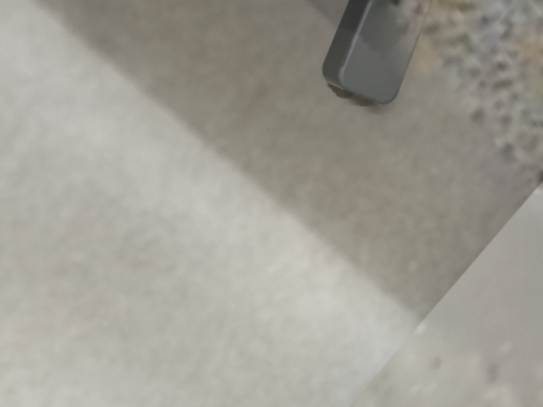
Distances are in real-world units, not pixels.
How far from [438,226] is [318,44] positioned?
187mm

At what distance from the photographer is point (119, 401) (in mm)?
705

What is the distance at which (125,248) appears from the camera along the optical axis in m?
0.671

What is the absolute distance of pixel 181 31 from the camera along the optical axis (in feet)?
2.095

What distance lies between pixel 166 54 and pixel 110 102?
5.2cm

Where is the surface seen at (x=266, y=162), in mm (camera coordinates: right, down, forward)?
(-4, -31, 688)

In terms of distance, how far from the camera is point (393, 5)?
646 millimetres

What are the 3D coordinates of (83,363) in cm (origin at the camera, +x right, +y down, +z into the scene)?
(-14.1, 12.0, 68.6)

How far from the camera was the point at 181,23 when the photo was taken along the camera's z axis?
637 mm

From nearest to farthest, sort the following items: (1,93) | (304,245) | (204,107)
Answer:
(1,93)
(204,107)
(304,245)

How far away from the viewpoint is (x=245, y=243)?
701 mm

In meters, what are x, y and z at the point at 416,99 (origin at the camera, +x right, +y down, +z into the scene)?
(0.113, -0.081, 0.713)

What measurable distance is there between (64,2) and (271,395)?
1.154 feet

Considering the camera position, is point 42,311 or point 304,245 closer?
point 42,311

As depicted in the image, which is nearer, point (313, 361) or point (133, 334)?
point (133, 334)

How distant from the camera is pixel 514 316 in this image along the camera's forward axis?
70.2 cm

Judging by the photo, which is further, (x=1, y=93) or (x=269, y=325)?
(x=269, y=325)

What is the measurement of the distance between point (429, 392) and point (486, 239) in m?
0.142

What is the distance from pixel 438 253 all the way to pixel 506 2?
0.208 metres

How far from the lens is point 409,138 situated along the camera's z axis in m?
0.721

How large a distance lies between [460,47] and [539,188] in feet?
0.473

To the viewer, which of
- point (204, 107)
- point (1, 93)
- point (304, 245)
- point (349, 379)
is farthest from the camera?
point (349, 379)

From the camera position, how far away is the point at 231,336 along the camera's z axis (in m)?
0.720
